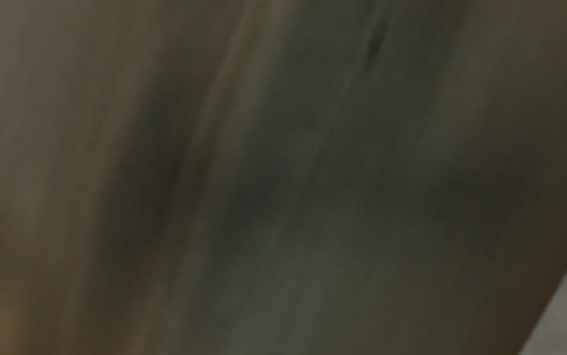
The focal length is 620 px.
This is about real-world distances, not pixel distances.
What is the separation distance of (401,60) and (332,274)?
0.082 m

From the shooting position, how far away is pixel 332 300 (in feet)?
0.820

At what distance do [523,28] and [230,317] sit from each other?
0.478ft

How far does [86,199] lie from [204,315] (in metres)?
0.063

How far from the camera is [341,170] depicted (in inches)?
9.14

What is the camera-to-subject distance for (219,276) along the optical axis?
0.237 metres

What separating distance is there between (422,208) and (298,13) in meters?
0.085

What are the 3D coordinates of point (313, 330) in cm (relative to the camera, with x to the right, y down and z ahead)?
(0.9, 5.6, 25.3)

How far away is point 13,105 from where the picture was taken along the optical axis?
0.199 m

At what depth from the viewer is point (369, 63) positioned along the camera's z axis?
22.1 centimetres

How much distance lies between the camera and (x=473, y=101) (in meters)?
0.233

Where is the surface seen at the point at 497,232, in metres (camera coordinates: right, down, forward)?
(0.075, 0.018, 0.253)

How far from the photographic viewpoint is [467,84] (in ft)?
0.756

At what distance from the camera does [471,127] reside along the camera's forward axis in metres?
0.237

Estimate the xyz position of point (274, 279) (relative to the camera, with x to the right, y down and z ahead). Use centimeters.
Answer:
(-0.5, 3.6, 24.2)

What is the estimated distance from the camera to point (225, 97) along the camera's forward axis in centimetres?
21.4
